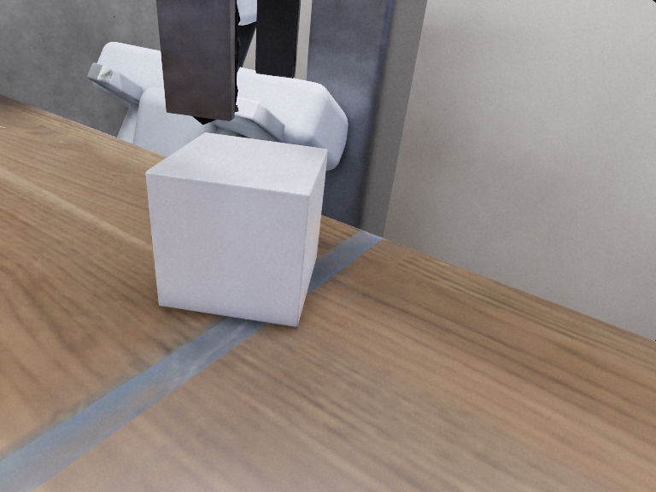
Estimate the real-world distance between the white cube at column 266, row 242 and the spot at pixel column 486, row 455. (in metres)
0.112 metres or so.

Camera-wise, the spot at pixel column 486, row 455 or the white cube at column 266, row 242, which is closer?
The spot at pixel column 486, row 455 is nearer the lens.

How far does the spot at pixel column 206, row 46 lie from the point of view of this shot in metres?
I'd estimate 0.120 metres.

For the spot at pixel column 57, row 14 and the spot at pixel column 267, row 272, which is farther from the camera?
My answer is the spot at pixel column 57, row 14.

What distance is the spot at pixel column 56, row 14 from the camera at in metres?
Its depth is about 1.202 metres.

